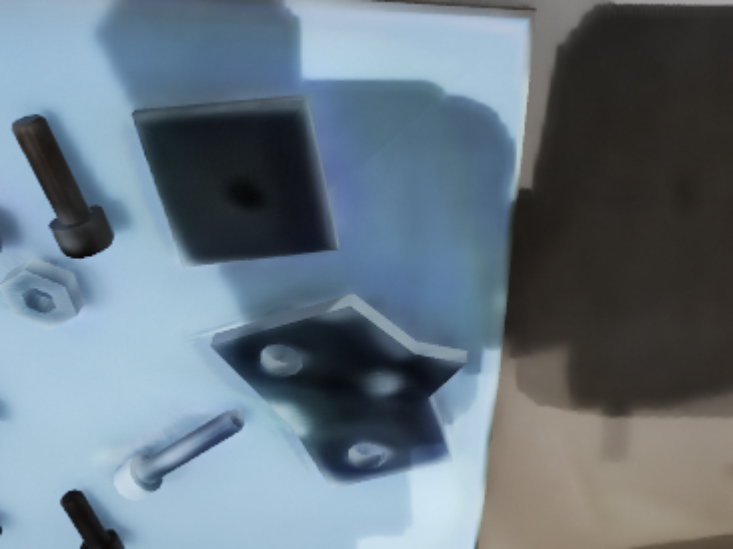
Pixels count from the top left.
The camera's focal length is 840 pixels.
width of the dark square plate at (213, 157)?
2.1cm
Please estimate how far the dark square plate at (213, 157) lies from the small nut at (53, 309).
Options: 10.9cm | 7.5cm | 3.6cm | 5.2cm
3.6cm
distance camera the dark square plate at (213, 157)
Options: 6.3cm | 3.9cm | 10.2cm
10.2cm
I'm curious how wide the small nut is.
1.0cm
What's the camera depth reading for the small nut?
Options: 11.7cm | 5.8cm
11.7cm
